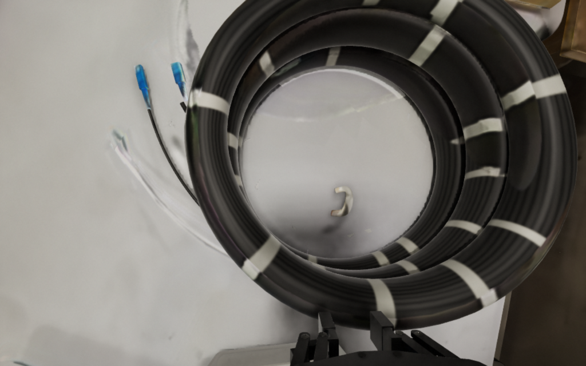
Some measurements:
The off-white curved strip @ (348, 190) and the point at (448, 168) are 11.6 centimetres apart.
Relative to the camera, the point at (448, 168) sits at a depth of 32.1 centimetres.
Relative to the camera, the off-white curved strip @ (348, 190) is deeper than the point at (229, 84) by 11.2 centimetres.
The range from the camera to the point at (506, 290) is 21.0 centimetres.
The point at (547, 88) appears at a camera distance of 22.3 centimetres.
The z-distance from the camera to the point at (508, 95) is 24.7 centimetres.
